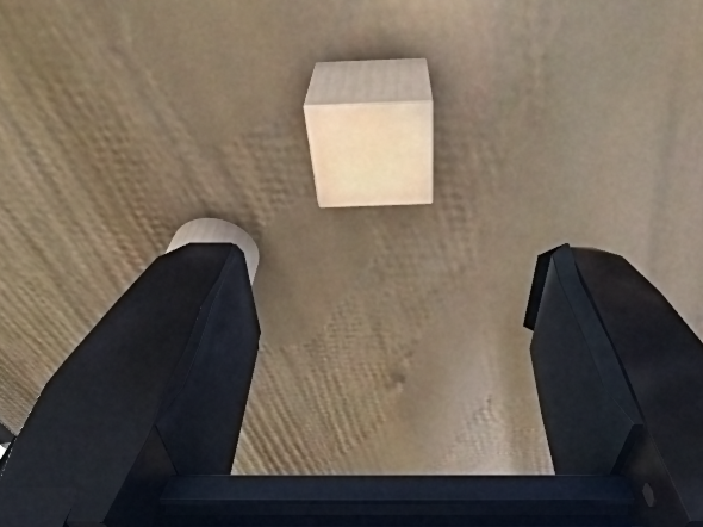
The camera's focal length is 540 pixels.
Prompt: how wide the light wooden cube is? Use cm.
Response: 3.0cm

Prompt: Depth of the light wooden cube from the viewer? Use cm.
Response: 12.7cm

